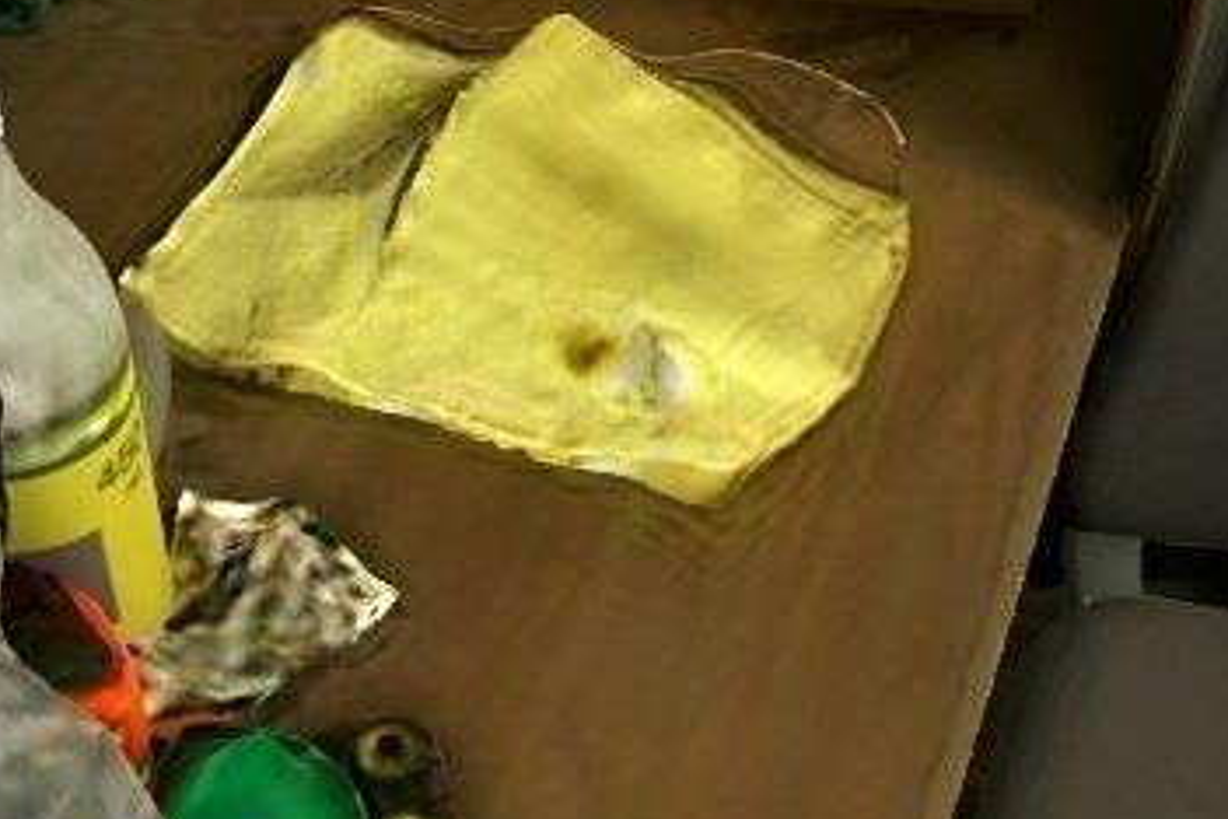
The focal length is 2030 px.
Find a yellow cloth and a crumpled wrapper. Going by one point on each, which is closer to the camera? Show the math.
Yellow cloth: at (495, 309), depth ≈ 62.4 cm
Crumpled wrapper: at (278, 575), depth ≈ 55.8 cm
Compare the depths: 55.8 < 62.4
Closer to the camera: crumpled wrapper
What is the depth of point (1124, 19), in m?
0.769
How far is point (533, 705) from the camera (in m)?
0.556
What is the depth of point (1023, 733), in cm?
71.9
